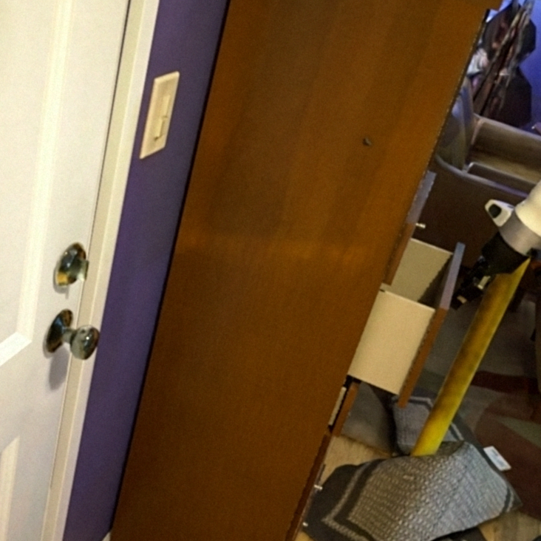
1. Estimate the camera's range to pixel 19,415.
1.08 m
2. The barrier post at 477,334 is how far from the camera?
1.99 m
3. Measure the straight-line distance from pixel 429,382 to the barrier post at 477,334.
1.01 m
4. Depth of the brown wooden furniture at 406,237 from the viewer?
1.32 m
5. how far is the brown wooden furniture at 406,237 from pixel 254,129 in real life
0.32 m
6. Is pixel 343,38 nearer than 3 m to the camera or not?
Yes
7. Less than 1.5 m from the camera: is that where pixel 513,445 is?
No
8. Can you tell me which is farther away, pixel 429,382 or pixel 247,370?
Pixel 429,382
